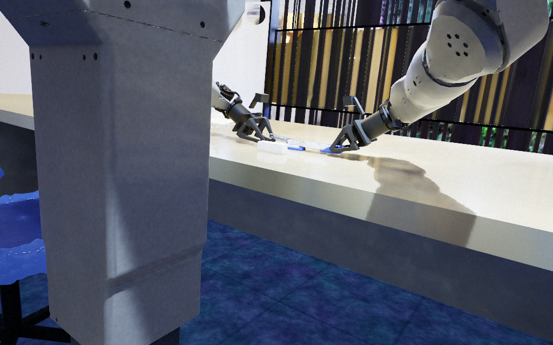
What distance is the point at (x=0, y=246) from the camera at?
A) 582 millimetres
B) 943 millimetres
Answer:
B
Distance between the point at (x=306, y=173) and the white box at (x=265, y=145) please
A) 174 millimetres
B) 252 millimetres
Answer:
B
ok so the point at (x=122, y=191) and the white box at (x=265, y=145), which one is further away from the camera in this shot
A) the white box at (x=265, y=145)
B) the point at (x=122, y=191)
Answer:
A
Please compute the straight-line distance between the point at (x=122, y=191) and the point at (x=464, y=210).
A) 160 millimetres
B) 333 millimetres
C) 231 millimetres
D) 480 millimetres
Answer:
D
